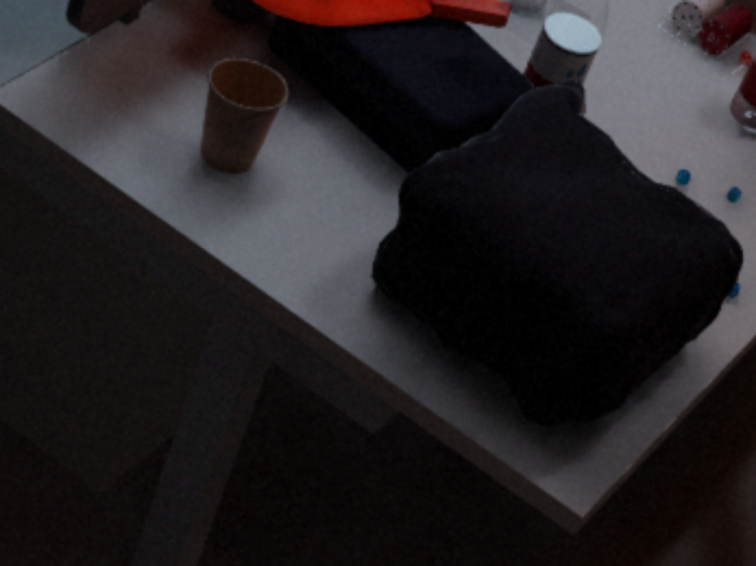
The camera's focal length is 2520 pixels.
Prompt: Not the length, the width: how wide is the black bag located at [578, 281]?
a: 0.14m
b: 0.29m
Response: b

Prompt: For this image, determine the depth of the dark case located at [360, 107].
a: 2.57m
b: 11.56m
c: 5.45m
Response: a

Prompt: I want to know how far the black bag located at [578, 281] is from the camera.
a: 0.95m
b: 2.29m
c: 1.47m
d: 3.55m
Response: b

